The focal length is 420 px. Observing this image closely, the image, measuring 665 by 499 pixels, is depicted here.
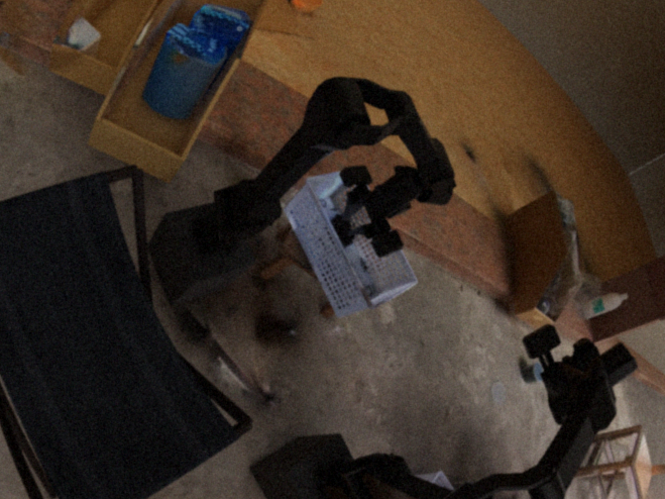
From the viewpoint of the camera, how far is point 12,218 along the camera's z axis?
38.0 centimetres

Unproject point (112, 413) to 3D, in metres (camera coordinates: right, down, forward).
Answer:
(-0.234, 0.176, 0.388)

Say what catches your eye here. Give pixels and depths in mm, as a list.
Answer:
- blue plastic pack (188, 53): 754 mm
- wooden chair (640, 457): 1370 mm
- brown open-top bin (531, 240): 1580 mm
- black folding stool (111, 391): 400 mm
- white basket (316, 186): 877 mm

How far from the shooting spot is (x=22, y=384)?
34.3 cm

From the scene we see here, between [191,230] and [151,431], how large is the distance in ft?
1.394

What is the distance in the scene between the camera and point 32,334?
0.371 meters

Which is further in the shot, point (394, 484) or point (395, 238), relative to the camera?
point (395, 238)

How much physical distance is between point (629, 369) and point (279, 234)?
0.816m

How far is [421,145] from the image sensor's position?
589mm

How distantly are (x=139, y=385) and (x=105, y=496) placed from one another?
0.132 meters

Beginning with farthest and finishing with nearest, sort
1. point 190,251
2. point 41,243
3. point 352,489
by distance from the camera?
point 190,251 → point 352,489 → point 41,243

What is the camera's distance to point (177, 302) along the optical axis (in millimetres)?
812

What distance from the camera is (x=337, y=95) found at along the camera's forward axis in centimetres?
47.8

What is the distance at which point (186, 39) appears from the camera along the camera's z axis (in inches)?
29.90

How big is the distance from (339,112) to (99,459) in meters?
0.462

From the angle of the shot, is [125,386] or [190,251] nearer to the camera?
[125,386]

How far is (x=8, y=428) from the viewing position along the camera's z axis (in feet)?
1.250

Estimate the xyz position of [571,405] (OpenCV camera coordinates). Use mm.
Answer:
(326, 211, 488)
